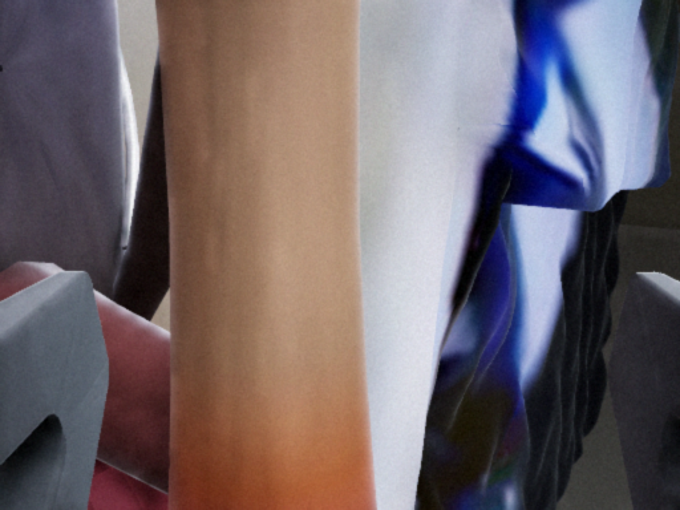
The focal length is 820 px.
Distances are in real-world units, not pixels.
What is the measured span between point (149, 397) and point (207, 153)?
0.052 meters

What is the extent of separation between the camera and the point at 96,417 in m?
0.084

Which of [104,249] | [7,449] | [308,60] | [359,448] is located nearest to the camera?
[7,449]

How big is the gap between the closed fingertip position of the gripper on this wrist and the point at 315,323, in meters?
0.044

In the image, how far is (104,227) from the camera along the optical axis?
195 millimetres

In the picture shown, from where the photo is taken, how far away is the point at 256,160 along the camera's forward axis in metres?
0.121

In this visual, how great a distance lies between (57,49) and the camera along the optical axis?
0.177m

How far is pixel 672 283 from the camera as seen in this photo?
76 millimetres

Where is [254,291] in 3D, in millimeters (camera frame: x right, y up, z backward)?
(-13, -6, -126)

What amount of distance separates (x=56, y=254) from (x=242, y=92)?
3.34 inches

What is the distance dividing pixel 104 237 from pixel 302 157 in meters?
0.090

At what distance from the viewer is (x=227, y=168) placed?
0.122 m

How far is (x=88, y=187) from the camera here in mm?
189

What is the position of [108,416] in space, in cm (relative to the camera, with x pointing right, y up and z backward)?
(-4.3, -3.0, -15.2)

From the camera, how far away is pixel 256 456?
0.131 metres

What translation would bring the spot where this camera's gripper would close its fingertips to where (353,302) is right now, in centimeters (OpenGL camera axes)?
(0.0, -0.1, -5.0)

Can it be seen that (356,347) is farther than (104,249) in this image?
No

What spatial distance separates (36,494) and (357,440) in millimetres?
75

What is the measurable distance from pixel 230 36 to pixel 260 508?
7.4cm

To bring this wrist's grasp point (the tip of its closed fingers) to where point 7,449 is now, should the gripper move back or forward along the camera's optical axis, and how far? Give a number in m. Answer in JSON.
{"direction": "back", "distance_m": 0.023}

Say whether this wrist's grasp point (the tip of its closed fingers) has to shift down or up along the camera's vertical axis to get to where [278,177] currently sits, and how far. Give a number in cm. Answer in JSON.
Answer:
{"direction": "up", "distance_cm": 1.8}

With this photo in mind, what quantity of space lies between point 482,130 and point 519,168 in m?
0.053

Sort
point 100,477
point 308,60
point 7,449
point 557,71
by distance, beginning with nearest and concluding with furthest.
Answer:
point 7,449 < point 308,60 < point 100,477 < point 557,71

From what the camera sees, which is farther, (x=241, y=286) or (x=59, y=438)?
(x=241, y=286)

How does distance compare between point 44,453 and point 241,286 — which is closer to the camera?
point 44,453

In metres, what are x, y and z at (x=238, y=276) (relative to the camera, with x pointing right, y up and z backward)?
(-0.016, -0.003, -0.125)

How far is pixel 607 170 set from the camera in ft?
2.204
